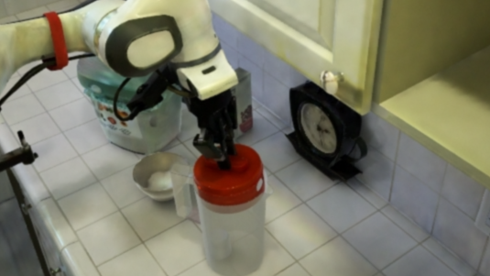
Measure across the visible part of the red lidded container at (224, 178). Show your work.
Real size: about 11.9 cm
Endpoints: (197, 188), (262, 166)
Size in the image = sqrt((262 - 197)^2 + (188 - 166)^2) = 69 px
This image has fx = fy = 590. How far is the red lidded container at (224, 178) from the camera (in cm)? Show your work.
Distance = focal length * real size / size in the image = 590 * 11.9 / 69 = 101.8 cm
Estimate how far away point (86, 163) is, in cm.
140.3
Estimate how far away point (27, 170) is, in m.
1.39
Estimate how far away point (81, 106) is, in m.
1.59
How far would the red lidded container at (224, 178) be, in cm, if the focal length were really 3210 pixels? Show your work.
Distance = focal length * real size / size in the image = 3210 * 11.9 / 69 = 553.6 cm
